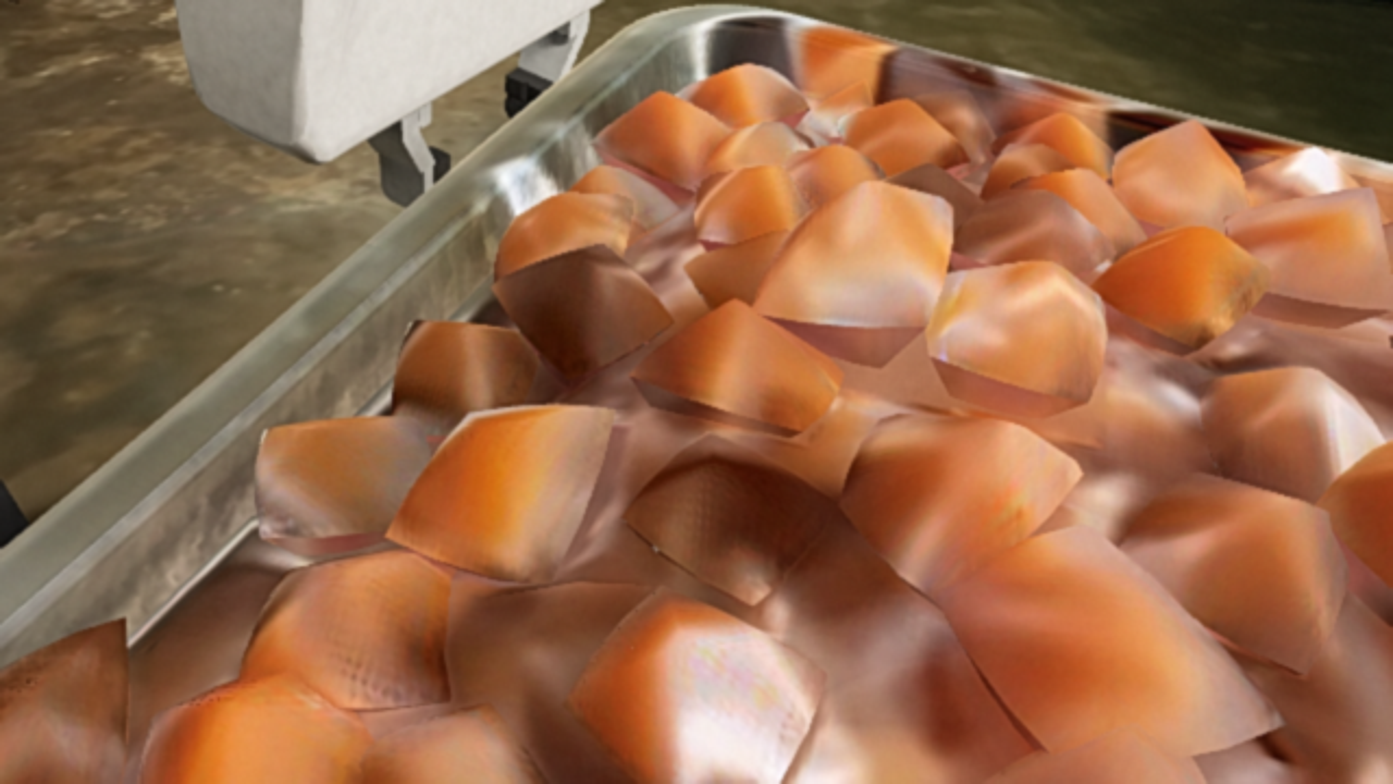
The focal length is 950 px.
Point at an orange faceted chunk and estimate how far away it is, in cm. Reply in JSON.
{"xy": [706, 678], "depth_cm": 8.8}
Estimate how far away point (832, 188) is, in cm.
17.3
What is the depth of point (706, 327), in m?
0.125
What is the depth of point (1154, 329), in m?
0.140
